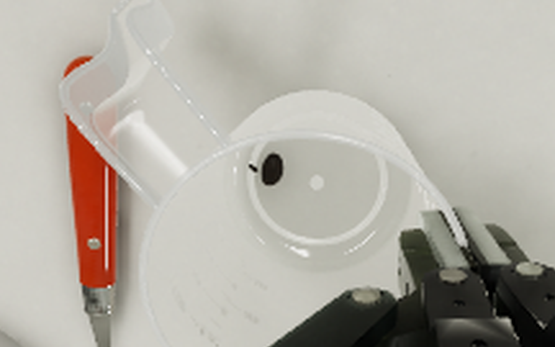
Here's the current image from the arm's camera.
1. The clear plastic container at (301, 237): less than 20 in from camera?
yes
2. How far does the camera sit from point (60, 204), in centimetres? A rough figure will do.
Around 24 cm.
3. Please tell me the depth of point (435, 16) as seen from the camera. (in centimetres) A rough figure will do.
Roughly 21 cm.
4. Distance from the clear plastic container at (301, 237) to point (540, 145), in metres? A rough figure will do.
Just about 0.09 m.
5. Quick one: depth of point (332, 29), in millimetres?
Roughly 210 mm from the viewpoint.
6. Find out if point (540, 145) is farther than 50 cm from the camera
no
